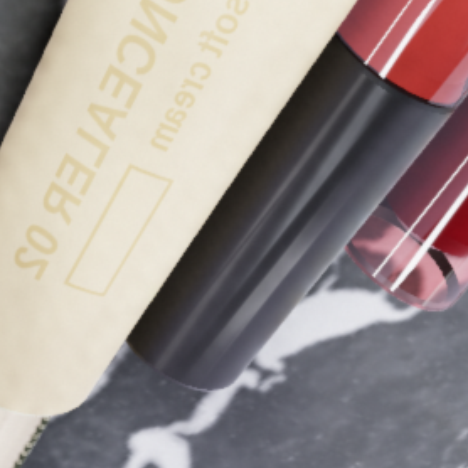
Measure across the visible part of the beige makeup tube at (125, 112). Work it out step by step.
Physical span ≈ 2.0 cm
Opposite edges: (42, 55), (230, 184)
Span in pixels = √((230 − 42)² + (184 − 55)²) = 228 px
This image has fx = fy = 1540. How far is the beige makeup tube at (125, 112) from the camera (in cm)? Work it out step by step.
Distance = focal length × physical span / span in pixels = 1540 × 2.0 / 228 = 13.5 cm
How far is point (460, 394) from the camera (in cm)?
19.2
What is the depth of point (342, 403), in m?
0.189
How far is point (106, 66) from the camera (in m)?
0.131
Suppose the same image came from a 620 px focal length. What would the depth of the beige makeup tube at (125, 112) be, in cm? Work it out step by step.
Distance = focal length × physical span / span in pixels = 620 × 2.0 / 228 = 5.4 cm
